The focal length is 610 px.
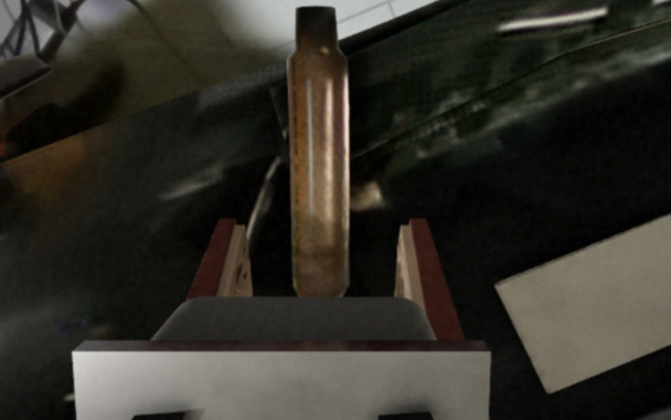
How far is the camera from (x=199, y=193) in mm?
162

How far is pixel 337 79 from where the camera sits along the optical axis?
13.6cm

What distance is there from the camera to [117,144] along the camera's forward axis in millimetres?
182

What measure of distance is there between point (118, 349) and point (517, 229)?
131 mm

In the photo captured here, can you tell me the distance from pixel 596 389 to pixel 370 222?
7.7 cm

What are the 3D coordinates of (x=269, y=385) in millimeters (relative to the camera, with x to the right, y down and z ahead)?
(-4, 11, 40)

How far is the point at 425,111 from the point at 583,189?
4.5cm

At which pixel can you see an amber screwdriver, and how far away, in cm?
[313, 125], 13.7 cm

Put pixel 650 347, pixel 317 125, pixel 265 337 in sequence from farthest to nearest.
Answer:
1. pixel 650 347
2. pixel 317 125
3. pixel 265 337

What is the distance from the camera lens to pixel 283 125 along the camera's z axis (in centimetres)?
15.0

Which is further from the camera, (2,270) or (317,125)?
(2,270)

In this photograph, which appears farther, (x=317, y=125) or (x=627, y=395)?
(x=627, y=395)

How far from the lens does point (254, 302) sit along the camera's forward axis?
0.055 meters

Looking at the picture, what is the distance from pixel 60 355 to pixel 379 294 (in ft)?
0.283

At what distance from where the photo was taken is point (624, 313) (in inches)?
6.19

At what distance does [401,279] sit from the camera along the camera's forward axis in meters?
0.126

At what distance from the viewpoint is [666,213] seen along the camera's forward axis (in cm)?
15.5

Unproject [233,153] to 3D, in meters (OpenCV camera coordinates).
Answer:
(-0.028, -0.016, 0.169)
